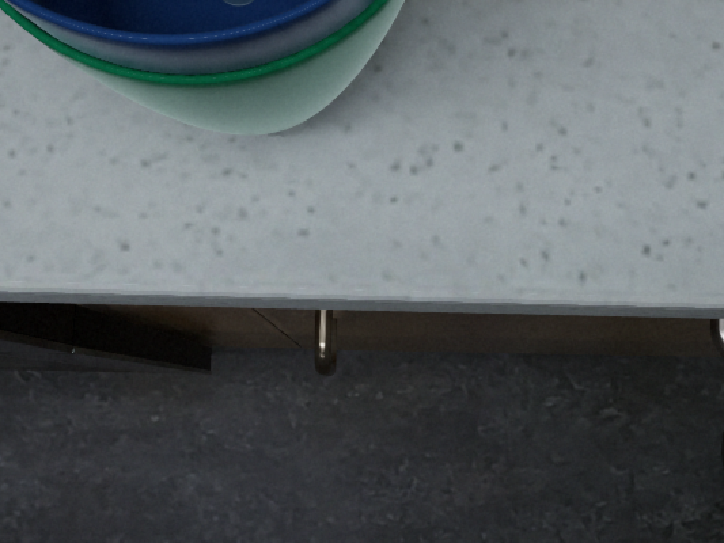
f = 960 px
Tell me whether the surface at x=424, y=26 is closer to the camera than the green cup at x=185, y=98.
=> nope
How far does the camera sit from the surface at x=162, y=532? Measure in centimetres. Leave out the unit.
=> 106.4
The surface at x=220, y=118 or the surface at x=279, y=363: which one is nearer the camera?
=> surface at x=220, y=118
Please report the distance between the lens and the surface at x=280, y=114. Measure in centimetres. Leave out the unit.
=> 17.5
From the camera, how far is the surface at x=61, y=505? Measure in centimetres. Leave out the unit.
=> 106.6
